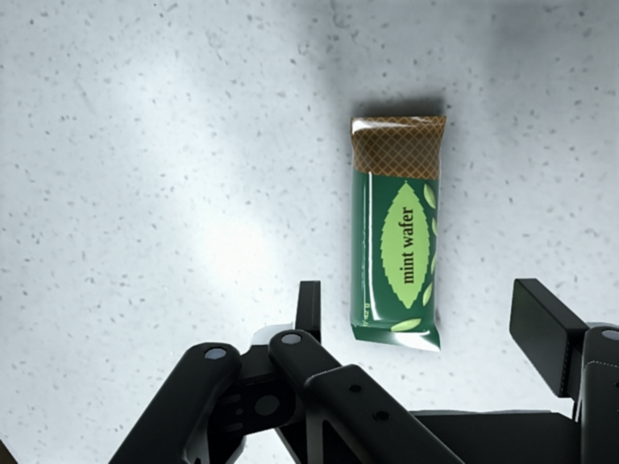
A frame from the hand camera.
Input: Guess how far the point at column 573, row 446 is from the lens. In cm, please. Round it. Format: JSON
Output: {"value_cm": 9}
Input: I'd like the distance from the camera to the green snack pack located at column 393, row 301. In cm, please. Round it. Format: JSON
Output: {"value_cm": 24}
Input: Which of the two, the point at column 88, row 120 or the point at column 499, row 399, is further from the camera? Format: JSON
Output: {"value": "point at column 499, row 399"}
Input: Measure the green snack pack located at column 393, row 301 to the point at column 384, row 12, straight line. In cm, please. Round it. Format: JSON
Output: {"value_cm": 14}
Input: depth of the point at column 139, row 195
In cm, please. Round it. Format: JSON
Output: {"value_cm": 25}
